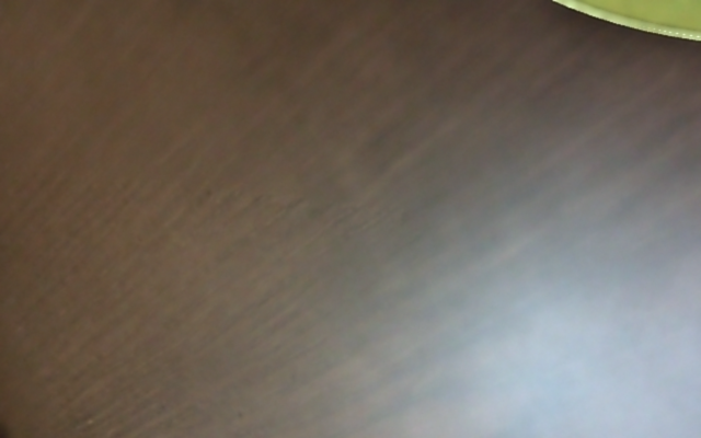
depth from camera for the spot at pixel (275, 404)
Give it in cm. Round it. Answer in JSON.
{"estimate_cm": 23}
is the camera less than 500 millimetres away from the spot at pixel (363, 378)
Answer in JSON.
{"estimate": true}
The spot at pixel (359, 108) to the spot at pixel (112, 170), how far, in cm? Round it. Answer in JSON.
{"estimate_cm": 9}
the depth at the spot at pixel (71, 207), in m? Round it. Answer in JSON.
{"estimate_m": 0.24}
